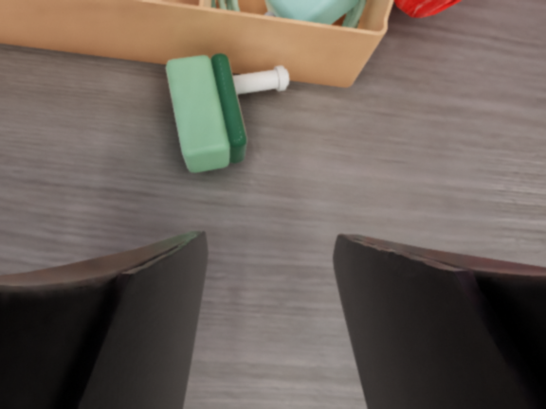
Q1. Verify: the spot at pixel 192,322 has smaller depth from the camera than the green block at 193,95.
A1. Yes.

Q2. What's the as-the-crow-flies distance from the spot at pixel 245,5 to the spot at pixel 192,322?
A2. About 177 mm.

Q3. The spot at pixel 245,5 — depth?
A3. About 193 mm.

Q4. What's the distance from my viewpoint to the spot at pixel 523,25?
A4. About 219 mm.

